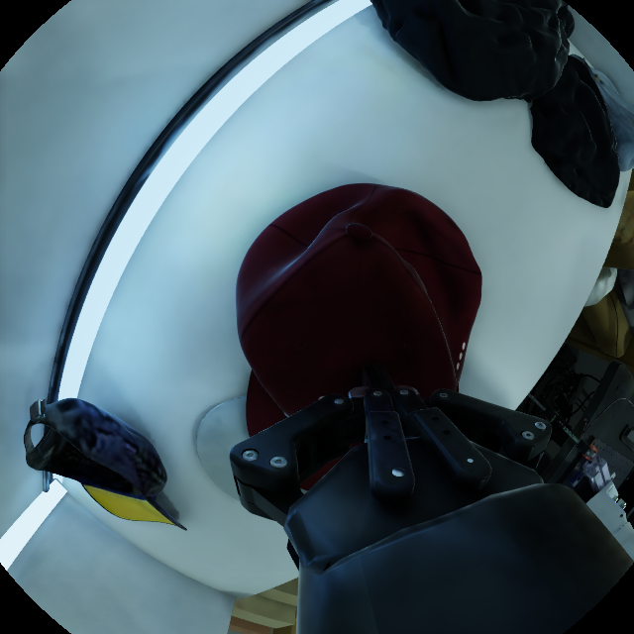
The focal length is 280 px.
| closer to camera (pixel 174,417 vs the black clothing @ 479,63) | black clothing @ 479,63 |
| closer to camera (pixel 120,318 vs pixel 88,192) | pixel 88,192 |
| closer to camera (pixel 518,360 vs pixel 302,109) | pixel 302,109 |
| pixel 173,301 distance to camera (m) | 0.237 |
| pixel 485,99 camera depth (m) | 0.180 |
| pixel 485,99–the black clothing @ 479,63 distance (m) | 0.042 |
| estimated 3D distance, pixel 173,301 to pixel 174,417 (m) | 0.129 |
